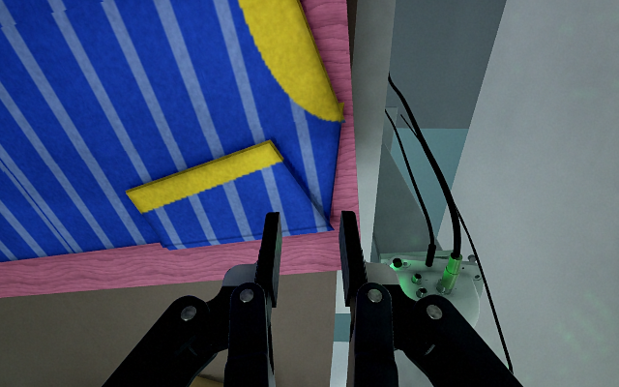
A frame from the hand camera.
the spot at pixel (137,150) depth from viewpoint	0.173 m
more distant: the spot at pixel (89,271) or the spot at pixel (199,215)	The spot at pixel (89,271)
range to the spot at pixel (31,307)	0.430 m
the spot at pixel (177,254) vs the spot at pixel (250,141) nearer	The spot at pixel (250,141)
